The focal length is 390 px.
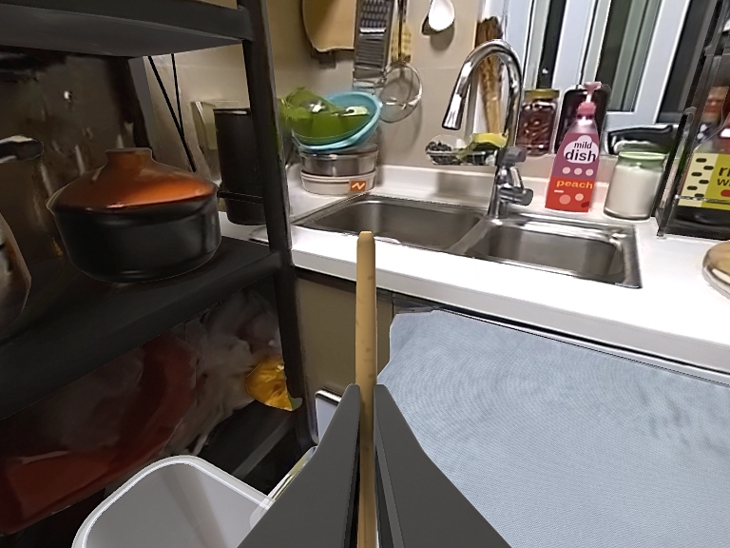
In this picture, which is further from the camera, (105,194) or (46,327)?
(105,194)

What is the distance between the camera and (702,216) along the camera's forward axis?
2.477 feet

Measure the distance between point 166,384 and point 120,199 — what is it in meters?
0.343

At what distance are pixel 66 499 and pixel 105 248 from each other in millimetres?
355

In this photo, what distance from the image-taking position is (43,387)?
17.30 inches

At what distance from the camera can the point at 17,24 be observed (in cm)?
45.2

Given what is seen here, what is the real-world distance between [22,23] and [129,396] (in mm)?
534

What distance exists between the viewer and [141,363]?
69.1 cm

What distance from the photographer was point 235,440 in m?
0.832

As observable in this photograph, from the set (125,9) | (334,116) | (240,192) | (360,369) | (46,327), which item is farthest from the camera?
(334,116)

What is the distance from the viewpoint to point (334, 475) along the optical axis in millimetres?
65

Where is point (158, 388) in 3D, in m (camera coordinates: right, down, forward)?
(-0.365, 0.202, 0.681)

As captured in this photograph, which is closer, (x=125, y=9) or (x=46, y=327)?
(x=125, y=9)

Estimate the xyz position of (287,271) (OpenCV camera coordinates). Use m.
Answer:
(-0.153, -0.005, 0.763)

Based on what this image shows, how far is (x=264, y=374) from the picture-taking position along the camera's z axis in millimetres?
843

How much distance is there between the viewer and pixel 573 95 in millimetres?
945

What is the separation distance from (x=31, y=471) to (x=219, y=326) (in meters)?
0.379
